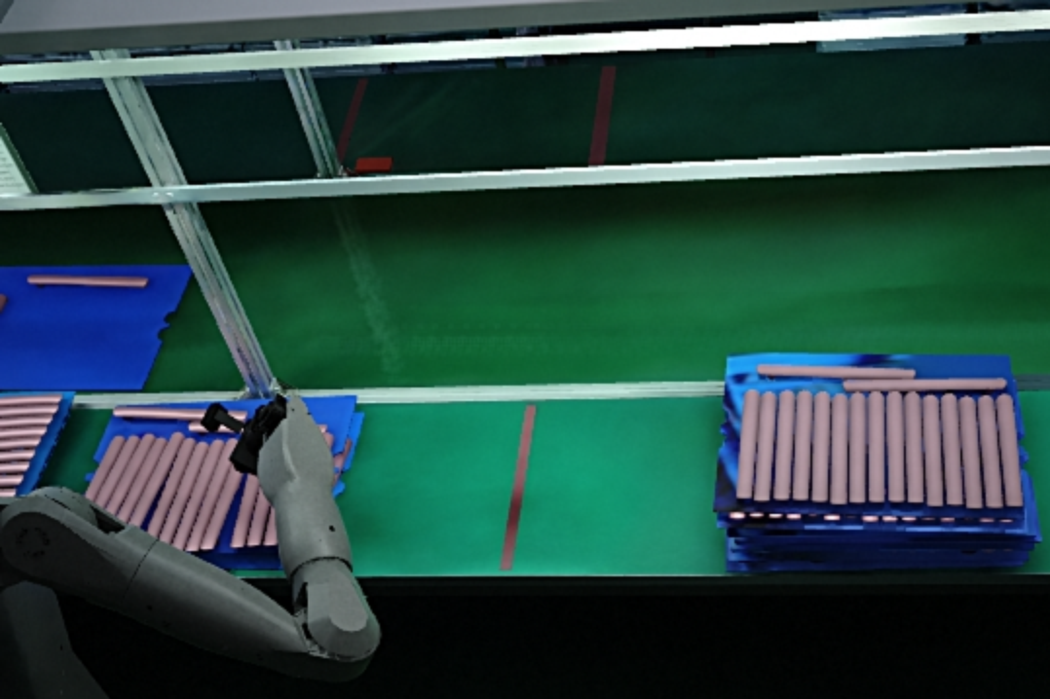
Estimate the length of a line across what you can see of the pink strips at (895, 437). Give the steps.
Actual size ≈ 44.9 cm
Endpoints: (740, 433), (1016, 441)
Size in pixels = √((1016 − 740)² + (441 − 433)²) = 276 px
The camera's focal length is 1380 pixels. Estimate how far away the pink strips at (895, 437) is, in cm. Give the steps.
Depth = focal length × actual size ÷ size in pixels = 1380 × 44.9 ÷ 276 = 224.5 cm
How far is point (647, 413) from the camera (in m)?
2.576
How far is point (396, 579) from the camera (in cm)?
240.2
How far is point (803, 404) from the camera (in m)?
2.354
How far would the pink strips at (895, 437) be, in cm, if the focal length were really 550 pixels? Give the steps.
Depth = focal length × actual size ÷ size in pixels = 550 × 44.9 ÷ 276 = 89.5 cm
